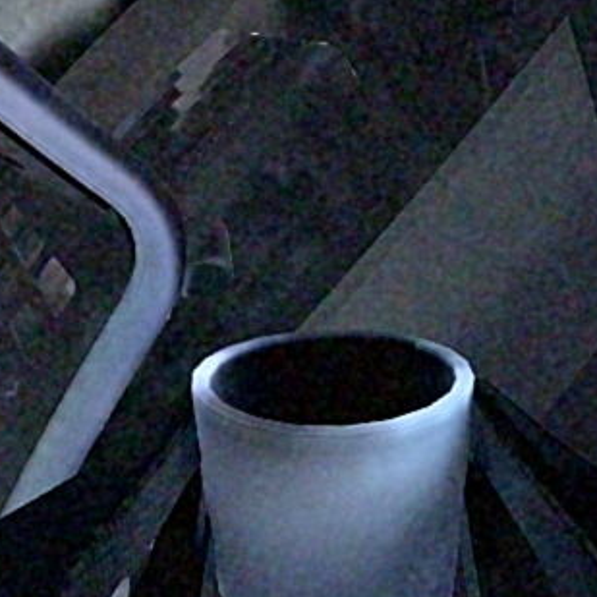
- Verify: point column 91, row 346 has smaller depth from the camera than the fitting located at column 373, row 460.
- no
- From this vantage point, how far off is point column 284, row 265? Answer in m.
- 0.611 m from the camera.
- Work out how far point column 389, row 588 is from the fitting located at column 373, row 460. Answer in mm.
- 26 mm or so.
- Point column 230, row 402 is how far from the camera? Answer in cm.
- It's 10.3 cm away.
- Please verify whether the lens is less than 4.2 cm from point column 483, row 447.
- no
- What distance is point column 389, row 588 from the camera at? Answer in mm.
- That's 76 mm.
